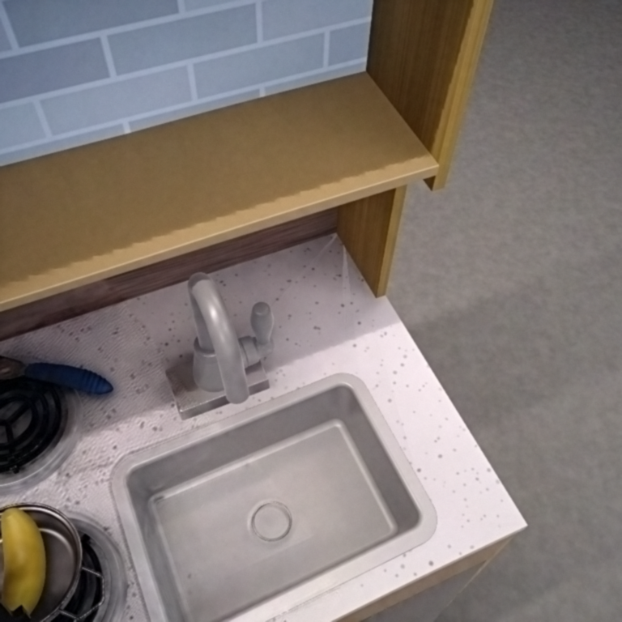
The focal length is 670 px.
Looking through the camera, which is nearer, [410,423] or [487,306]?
[410,423]

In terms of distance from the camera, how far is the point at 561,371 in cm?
140.1

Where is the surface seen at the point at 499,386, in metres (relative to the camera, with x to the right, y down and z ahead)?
(0.390, 0.157, 1.377)

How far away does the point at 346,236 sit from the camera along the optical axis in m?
0.761

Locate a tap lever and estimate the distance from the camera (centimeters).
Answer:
(262, 319), 60.3 centimeters

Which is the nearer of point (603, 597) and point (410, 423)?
point (410, 423)

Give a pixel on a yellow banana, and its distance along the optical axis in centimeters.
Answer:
[19,590], 49.4 centimeters

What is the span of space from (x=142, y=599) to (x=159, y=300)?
0.307 m

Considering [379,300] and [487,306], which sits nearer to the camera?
[379,300]

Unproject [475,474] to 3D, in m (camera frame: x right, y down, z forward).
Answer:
(0.155, 0.153, 0.625)

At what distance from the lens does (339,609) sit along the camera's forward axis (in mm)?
555

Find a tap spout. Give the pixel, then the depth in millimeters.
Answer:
(210,310), 487 millimeters

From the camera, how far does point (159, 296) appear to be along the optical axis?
732 mm

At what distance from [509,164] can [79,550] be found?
5.031 feet

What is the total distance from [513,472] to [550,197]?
0.762 m

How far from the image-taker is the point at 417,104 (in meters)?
0.512

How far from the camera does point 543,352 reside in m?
1.426

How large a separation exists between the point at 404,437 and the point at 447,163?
270mm

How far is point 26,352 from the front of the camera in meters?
0.687

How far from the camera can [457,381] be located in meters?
1.381
